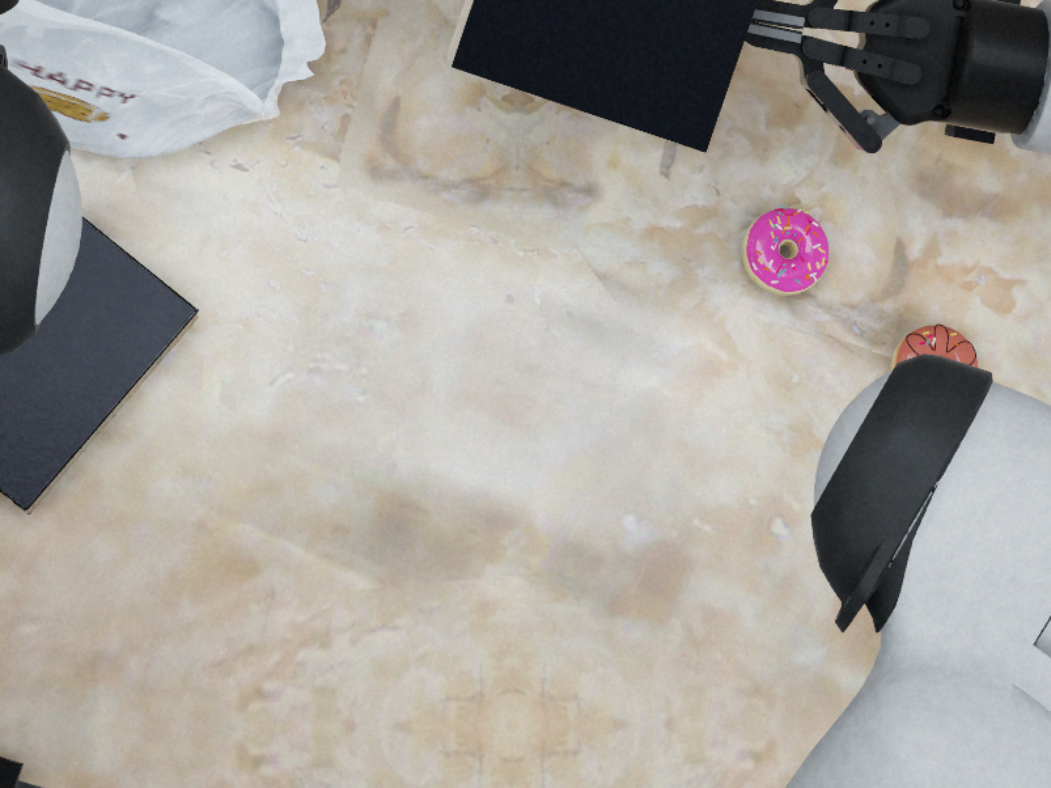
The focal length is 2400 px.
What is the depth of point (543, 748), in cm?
143.6
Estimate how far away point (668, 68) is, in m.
1.291
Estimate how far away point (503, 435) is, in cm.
147.1
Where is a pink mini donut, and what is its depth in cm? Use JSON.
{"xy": [796, 276], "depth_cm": 150.5}
